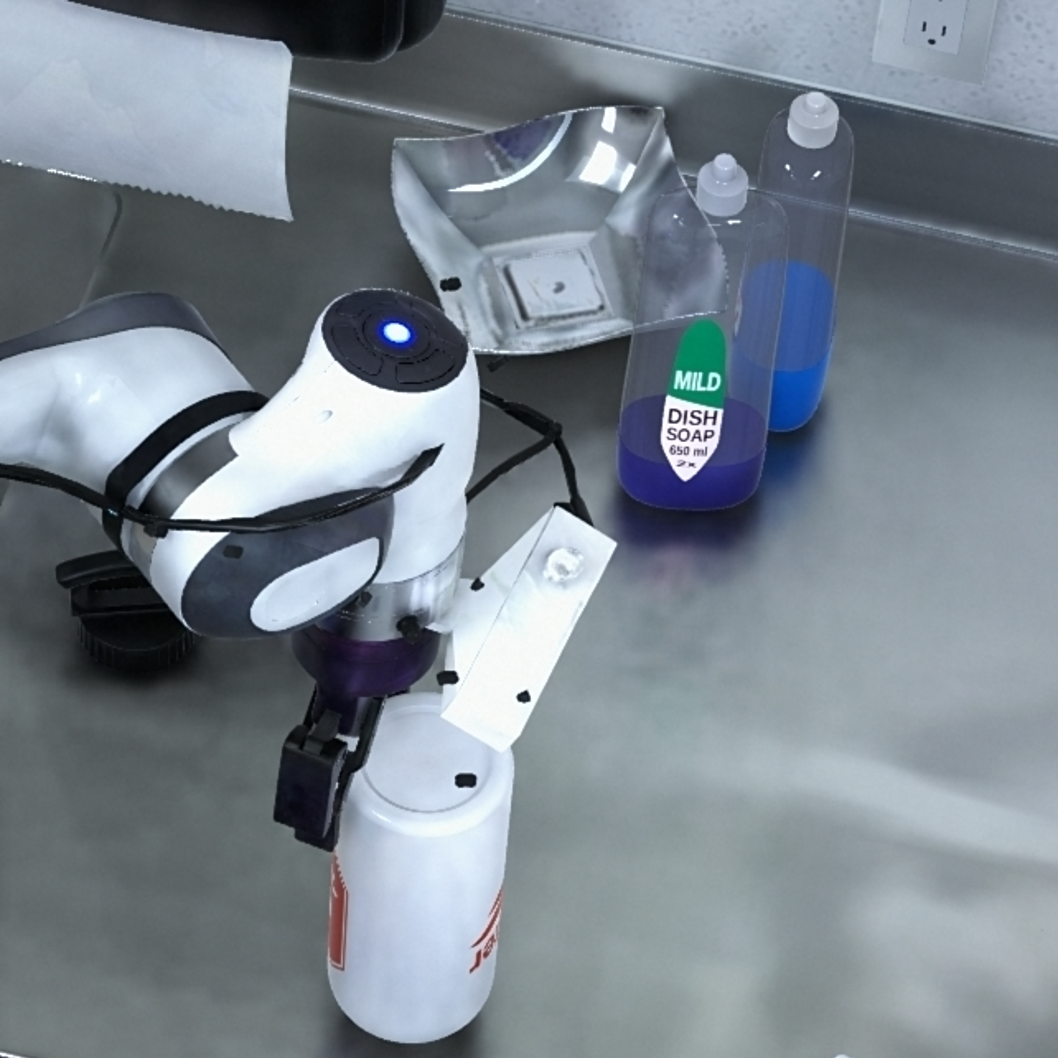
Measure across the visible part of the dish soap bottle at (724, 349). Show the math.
Physical size ≈ 8.4 cm
Endpoints: (631, 339), (776, 356)
Size in pixels = √((776 - 631)² + (356 - 339)²) = 146 px
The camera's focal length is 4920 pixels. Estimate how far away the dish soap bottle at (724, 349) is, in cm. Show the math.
Distance from the camera = focal length × physical size / size in pixels = 4920 × 8.4 / 146 = 283.1 cm
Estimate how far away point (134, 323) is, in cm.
228.7
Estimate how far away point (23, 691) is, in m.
2.809
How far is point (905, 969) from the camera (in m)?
2.738
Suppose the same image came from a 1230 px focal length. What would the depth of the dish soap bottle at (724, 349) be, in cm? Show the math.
Distance from the camera = focal length × physical size / size in pixels = 1230 × 8.4 / 146 = 70.8 cm
